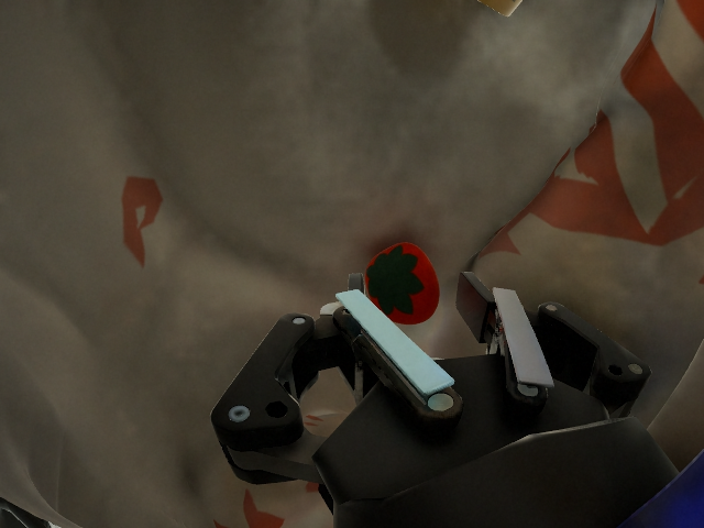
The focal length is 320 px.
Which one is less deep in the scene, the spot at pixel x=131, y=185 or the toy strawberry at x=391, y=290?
the spot at pixel x=131, y=185

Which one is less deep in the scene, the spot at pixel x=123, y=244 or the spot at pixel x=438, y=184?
the spot at pixel x=123, y=244

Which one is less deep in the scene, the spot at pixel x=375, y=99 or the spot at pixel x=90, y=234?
the spot at pixel x=90, y=234

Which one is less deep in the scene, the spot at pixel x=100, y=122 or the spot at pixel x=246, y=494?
the spot at pixel x=100, y=122

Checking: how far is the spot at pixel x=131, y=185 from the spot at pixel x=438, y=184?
5.8 in

